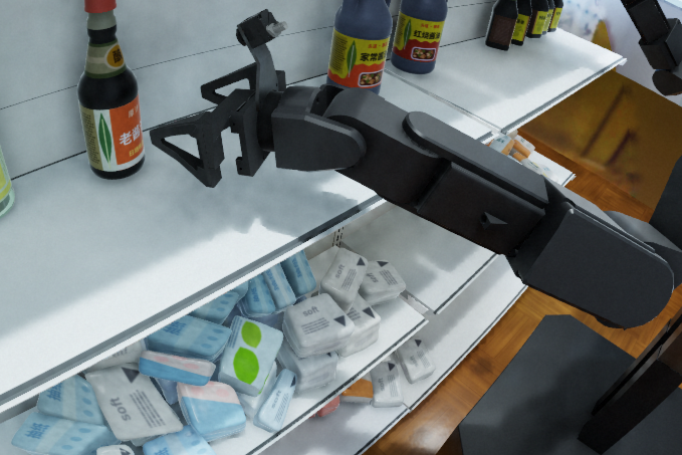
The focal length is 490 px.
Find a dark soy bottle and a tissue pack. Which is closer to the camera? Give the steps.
Dark soy bottle: at (118, 140), depth ≈ 48.6 cm
Tissue pack: at (316, 336), depth ≈ 76.1 cm
Comparison: 48.6 < 76.1
Closer: dark soy bottle
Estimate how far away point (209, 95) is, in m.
0.513
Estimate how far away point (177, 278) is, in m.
0.422
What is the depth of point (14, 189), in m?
0.471
